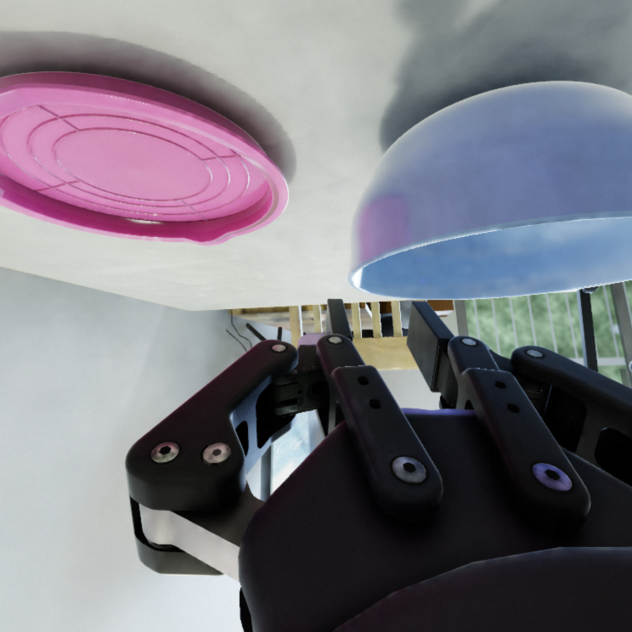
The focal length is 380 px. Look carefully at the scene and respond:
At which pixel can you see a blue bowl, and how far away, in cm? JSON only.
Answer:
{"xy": [571, 207], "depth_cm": 10.8}

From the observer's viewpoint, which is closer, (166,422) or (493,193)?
(166,422)

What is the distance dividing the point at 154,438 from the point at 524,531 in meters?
0.071

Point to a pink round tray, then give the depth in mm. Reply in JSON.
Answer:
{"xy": [74, 166], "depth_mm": 204}

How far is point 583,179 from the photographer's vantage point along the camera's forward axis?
4.32 inches

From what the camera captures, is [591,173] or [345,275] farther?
[345,275]

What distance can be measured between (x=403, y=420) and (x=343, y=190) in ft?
0.650

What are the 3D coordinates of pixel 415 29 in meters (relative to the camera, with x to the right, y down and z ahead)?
(0.035, -0.101, 0.122)

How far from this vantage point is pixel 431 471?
0.072m

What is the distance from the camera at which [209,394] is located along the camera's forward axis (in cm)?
9.6

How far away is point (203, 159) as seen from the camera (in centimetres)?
20.0

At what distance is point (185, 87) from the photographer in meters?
0.147

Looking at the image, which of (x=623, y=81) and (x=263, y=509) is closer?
(x=263, y=509)

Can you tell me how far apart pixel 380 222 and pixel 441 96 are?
0.221 feet

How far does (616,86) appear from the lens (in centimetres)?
15.5

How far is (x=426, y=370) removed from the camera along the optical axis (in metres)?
0.148

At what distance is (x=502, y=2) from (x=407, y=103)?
0.172 feet

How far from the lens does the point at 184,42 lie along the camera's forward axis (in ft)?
0.408

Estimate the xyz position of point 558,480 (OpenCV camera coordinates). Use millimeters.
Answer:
(42, 28, 71)
